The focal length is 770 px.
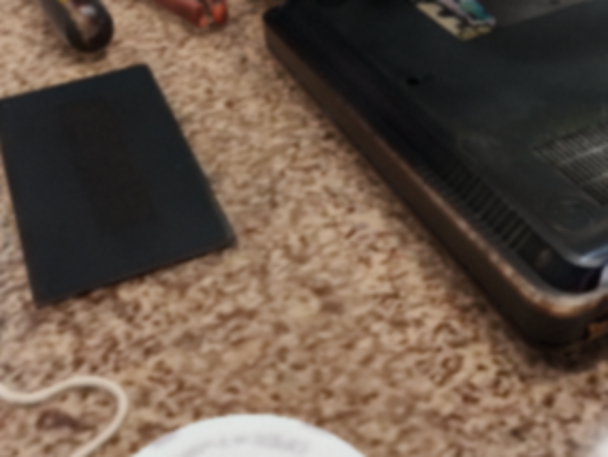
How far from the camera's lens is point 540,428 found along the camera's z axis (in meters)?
0.24

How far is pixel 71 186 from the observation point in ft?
1.08

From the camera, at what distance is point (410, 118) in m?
0.31

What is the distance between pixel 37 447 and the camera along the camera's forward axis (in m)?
0.24

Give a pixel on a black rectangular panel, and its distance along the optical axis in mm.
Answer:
(69, 178), 335 mm

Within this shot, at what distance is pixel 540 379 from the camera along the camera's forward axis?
10.04 inches

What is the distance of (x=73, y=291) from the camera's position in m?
0.29

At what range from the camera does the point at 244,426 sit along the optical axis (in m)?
0.14
